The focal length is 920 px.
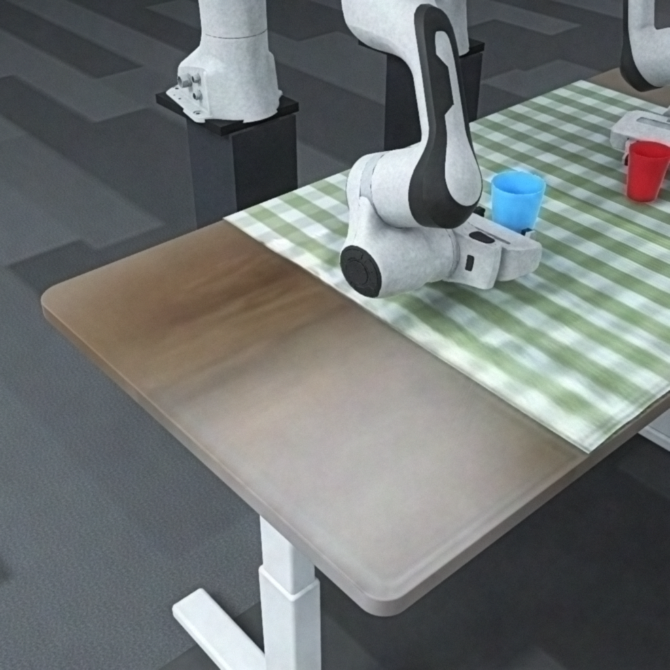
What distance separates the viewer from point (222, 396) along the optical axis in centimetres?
108.0

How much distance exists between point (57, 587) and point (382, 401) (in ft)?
3.372

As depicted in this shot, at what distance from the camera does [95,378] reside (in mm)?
2335

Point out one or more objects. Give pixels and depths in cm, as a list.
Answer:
- red cup [656,155]: 147.5 cm

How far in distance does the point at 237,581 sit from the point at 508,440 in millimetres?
953

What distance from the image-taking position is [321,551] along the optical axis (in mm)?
887

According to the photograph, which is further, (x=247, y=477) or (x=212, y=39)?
(x=212, y=39)

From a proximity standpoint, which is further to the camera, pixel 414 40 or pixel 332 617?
pixel 332 617

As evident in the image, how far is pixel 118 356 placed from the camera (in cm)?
114.3

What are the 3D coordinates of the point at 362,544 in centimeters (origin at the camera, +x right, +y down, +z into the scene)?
(2.7, 20.4, 89.5)

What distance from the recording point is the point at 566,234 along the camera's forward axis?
1391mm

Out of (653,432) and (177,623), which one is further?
(653,432)

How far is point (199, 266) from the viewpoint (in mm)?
1320

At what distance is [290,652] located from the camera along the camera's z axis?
1.372m

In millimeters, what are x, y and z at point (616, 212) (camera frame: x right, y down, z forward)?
(445, -194, 1448)

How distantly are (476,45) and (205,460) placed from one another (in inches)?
48.10

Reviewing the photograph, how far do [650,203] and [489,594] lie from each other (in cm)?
80.7

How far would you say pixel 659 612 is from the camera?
5.728ft
